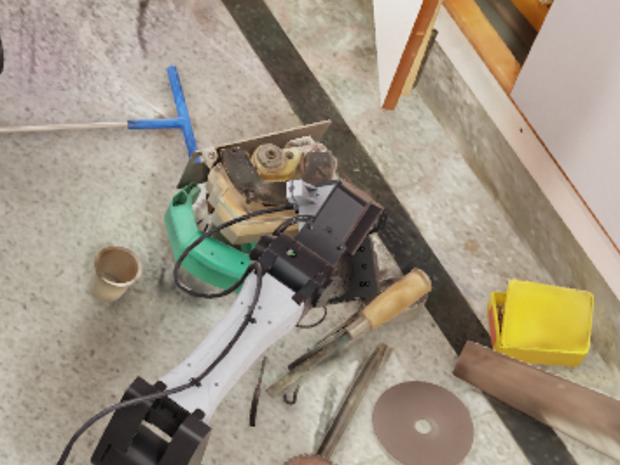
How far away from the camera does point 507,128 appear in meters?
3.503

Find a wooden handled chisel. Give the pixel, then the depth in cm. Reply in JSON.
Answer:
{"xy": [404, 287], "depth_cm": 340.9}

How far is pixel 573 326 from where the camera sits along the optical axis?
3440mm

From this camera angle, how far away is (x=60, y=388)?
3.281 m

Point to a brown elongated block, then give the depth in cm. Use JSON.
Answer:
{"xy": [544, 390], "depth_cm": 338.2}

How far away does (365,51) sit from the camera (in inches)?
145.32

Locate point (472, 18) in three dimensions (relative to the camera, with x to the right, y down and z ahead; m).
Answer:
(0.202, -0.266, 3.546)

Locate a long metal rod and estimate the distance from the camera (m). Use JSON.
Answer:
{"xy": [327, 450], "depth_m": 3.303}

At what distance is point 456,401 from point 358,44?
54.7 cm

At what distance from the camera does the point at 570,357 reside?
345.4cm

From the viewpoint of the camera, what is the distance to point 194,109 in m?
3.568

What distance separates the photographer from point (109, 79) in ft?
11.689

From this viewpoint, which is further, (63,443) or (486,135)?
(486,135)

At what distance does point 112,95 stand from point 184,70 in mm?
106

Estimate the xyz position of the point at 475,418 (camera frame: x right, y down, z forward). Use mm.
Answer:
(198, 222, 3395)

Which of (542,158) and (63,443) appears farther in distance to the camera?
(542,158)

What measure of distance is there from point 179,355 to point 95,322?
106mm

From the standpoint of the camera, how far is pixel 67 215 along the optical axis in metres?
3.426

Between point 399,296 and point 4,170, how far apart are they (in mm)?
499
